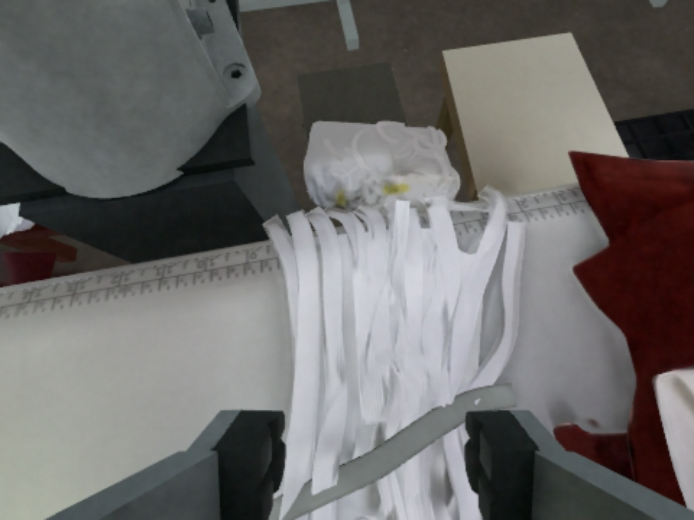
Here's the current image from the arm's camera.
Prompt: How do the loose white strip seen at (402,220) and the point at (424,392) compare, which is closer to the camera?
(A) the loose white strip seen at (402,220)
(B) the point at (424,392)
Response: B

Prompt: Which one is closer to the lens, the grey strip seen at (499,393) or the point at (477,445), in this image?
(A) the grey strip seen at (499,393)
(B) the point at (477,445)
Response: B

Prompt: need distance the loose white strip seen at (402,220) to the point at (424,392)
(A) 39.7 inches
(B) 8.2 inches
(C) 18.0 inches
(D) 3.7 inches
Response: D

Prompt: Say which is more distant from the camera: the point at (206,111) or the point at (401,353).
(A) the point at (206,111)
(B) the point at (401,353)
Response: A

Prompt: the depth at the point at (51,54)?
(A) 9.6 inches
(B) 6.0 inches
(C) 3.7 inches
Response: B

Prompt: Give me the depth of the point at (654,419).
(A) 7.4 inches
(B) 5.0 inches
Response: B

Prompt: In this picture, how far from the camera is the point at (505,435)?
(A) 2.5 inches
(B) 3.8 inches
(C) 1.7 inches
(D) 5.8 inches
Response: A

